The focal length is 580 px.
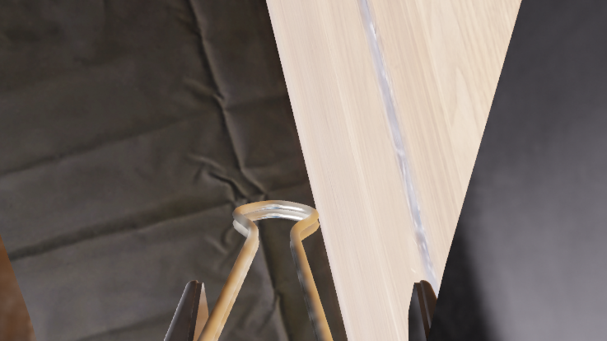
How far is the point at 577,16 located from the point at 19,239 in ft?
2.202

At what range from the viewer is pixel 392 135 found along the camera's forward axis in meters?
0.450

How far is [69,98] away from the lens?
2.121 ft

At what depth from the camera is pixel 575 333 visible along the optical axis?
0.056 metres

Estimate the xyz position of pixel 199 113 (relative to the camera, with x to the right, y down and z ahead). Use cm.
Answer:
(-12.1, -6.7, 67.9)

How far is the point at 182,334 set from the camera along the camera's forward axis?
0.105m

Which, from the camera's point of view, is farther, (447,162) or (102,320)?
(102,320)

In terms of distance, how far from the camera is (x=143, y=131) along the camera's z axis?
2.173 ft

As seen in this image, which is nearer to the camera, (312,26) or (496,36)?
(496,36)

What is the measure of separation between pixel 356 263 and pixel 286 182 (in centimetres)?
14.2

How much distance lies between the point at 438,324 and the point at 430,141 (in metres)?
0.322

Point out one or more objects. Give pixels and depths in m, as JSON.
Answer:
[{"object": "binder clip", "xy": [305, 220], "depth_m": 0.146}]

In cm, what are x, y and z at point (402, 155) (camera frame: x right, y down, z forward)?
(7.5, -1.2, 44.1)

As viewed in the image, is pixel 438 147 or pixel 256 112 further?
pixel 256 112

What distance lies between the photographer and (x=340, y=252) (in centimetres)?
64.8

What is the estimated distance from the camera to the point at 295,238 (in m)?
0.135

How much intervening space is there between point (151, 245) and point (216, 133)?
14.8 centimetres

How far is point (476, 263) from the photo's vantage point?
0.072m
